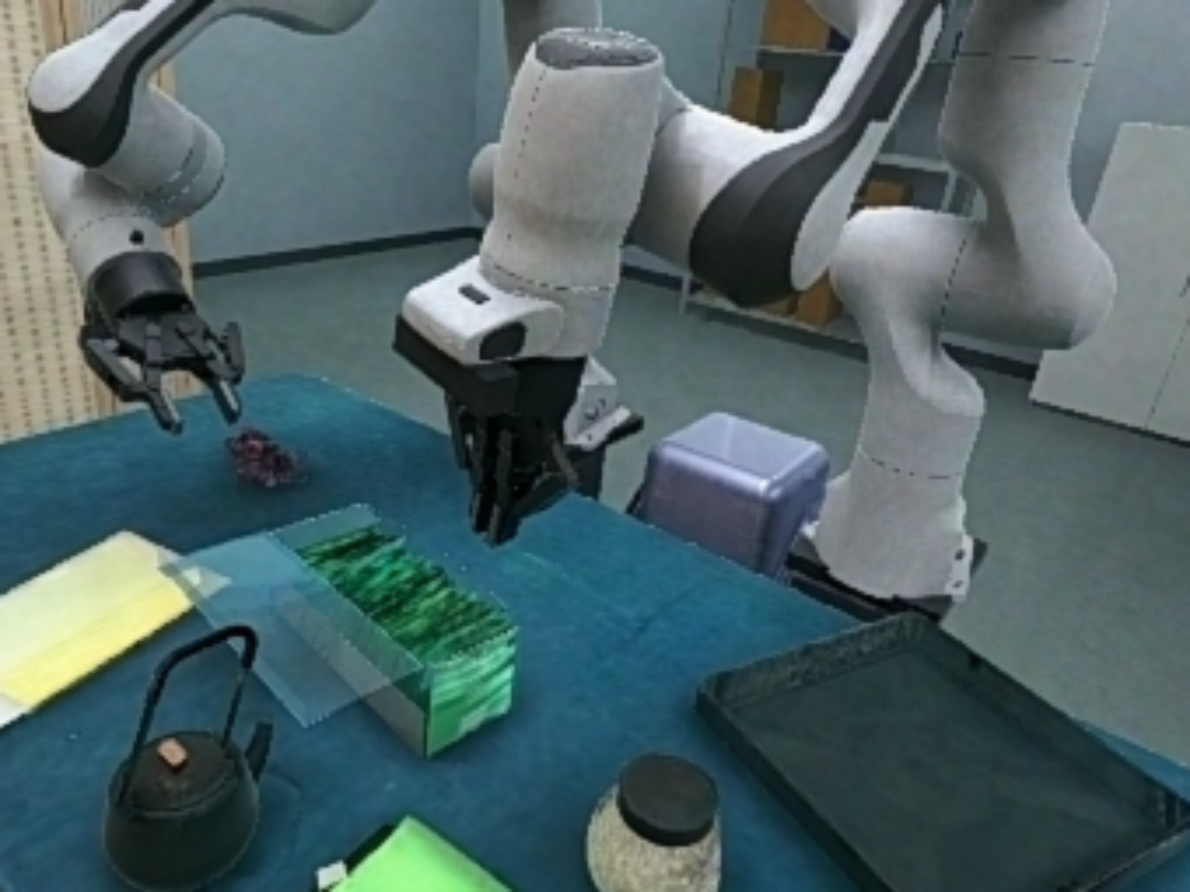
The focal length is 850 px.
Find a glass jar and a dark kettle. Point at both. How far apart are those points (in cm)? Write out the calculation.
Glass jar: at (680, 872), depth ≈ 52.7 cm
Dark kettle: at (225, 834), depth ≈ 54.1 cm
Gap across the image ≈ 28.7 cm
Depth gap = 54.1 − 52.7 = 1.4 cm
Total distance = √(gap across the image² + depth gap²) = √(28.7² + 1.4²) = 28.7 cm
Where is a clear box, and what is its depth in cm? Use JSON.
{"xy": [239, 582], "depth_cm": 69.7}
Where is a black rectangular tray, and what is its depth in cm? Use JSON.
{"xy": [894, 750], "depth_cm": 71.5}
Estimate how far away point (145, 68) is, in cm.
73.0
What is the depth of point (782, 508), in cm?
111.0
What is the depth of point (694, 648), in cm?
81.9
